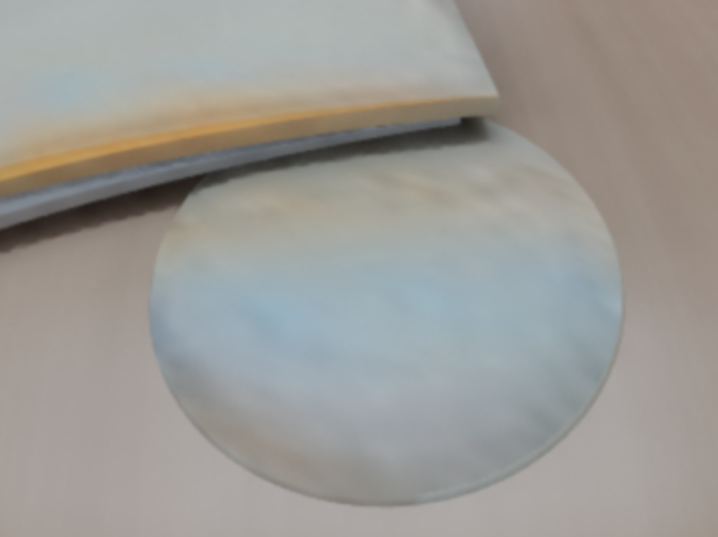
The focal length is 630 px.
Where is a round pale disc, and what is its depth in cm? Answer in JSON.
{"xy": [317, 303], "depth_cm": 8.5}
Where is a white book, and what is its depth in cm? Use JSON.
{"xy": [260, 68], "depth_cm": 9.9}
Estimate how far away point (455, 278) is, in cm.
8.7
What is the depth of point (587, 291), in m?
0.086
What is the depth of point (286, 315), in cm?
8.4
